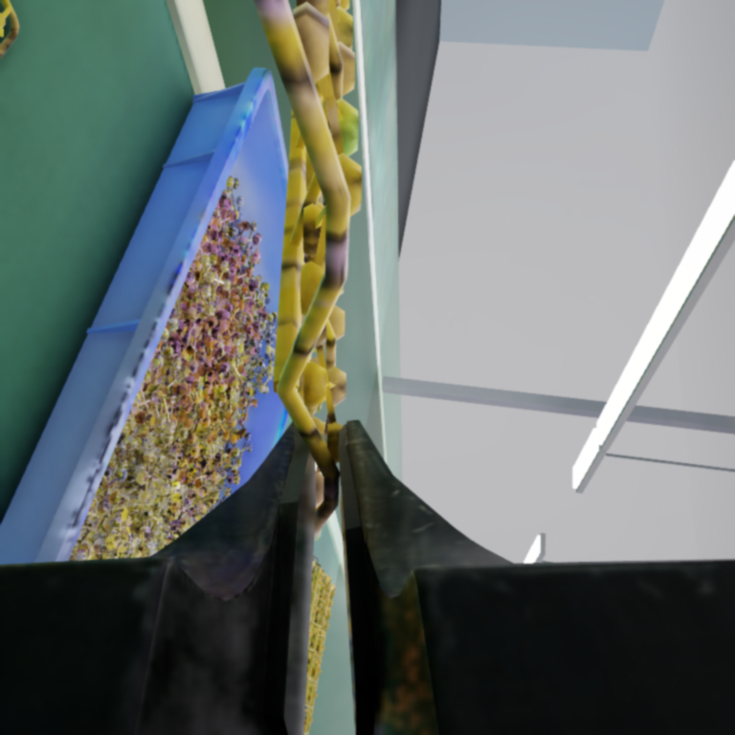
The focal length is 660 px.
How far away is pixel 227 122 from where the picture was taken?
18.52 inches

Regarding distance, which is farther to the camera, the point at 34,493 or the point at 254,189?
the point at 254,189

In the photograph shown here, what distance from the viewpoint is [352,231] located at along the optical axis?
4.053 ft

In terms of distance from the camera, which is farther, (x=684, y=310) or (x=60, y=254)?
(x=684, y=310)

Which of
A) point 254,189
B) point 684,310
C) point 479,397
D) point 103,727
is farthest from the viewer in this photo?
point 479,397

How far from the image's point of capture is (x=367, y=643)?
0.082 metres

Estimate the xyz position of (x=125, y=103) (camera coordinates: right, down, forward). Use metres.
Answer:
(-0.150, -0.164, 0.409)

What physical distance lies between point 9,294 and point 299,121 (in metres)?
0.300

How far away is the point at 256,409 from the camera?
68.3 cm

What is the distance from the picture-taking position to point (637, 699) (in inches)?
1.25

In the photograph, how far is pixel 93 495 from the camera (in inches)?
12.80

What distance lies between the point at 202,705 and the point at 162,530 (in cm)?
48.9

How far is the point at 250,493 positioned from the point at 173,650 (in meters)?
0.066

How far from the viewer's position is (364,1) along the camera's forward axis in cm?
110.9

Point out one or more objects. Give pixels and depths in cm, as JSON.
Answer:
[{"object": "plastic runner", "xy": [314, 232], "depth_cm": 11.7}]

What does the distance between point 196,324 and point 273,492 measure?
397 mm

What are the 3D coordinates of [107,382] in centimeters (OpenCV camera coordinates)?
(-14.4, 0.8, 36.5)

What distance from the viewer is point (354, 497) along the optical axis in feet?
0.329
